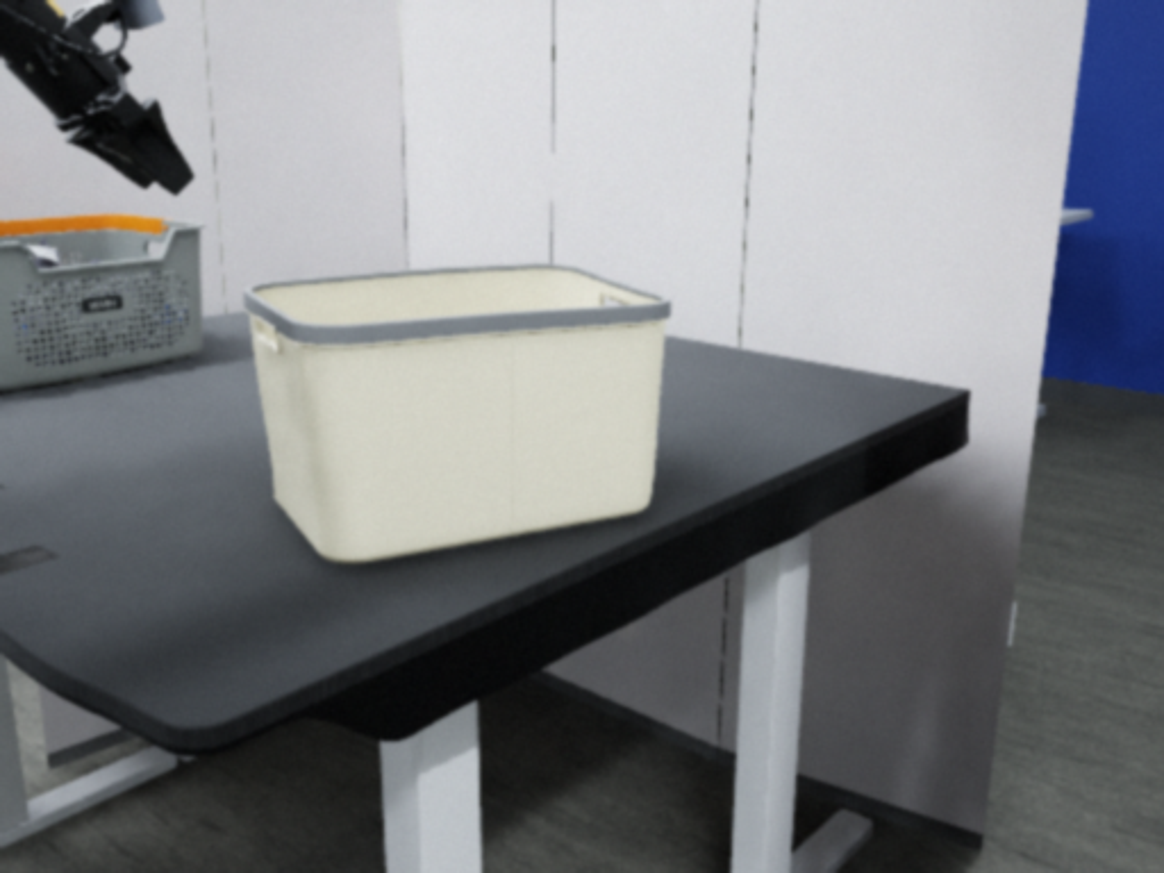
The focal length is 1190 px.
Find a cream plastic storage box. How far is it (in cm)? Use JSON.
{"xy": [442, 412], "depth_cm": 97.7}
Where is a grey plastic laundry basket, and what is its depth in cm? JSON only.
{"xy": [183, 273], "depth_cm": 168.2}
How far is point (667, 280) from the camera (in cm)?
193.5
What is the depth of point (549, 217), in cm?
209.0
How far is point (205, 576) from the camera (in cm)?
97.1
